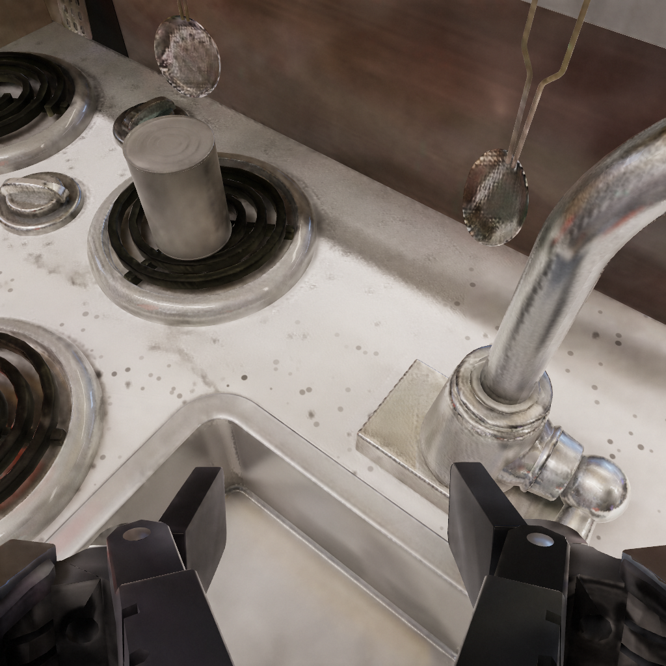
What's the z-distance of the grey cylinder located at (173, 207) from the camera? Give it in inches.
11.1 inches.
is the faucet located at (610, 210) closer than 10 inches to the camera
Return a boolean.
True
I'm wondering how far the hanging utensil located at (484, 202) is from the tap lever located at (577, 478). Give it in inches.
4.9 inches.
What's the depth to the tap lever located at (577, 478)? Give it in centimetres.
21.4 centimetres.
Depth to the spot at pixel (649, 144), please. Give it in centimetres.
12.2 centimetres.
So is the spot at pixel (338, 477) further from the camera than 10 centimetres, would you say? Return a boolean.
True
